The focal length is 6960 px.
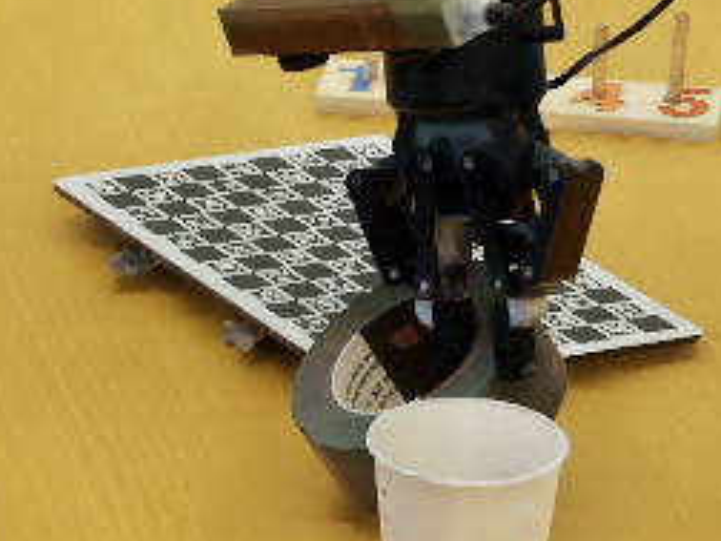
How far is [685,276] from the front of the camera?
138.83 inches

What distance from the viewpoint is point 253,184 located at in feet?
11.755

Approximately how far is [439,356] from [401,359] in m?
0.074

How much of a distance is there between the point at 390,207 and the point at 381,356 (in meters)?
0.078

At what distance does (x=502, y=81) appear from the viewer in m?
3.161

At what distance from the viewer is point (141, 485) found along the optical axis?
3.282 m

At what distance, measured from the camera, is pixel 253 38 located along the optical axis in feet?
10.328

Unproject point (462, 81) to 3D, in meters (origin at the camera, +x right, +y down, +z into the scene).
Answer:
(0.046, -0.086, 3.158)

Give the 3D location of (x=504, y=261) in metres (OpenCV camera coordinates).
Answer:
(0.066, -0.004, 3.174)

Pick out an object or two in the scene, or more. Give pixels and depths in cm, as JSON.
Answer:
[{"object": "white cup", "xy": [476, 539], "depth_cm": 305.4}, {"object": "wooden number board", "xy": [696, 118], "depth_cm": 369.2}]

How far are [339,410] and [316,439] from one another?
19 millimetres

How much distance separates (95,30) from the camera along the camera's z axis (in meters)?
3.820

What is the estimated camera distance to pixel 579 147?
12.076 feet

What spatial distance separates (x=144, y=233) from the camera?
11.497 ft
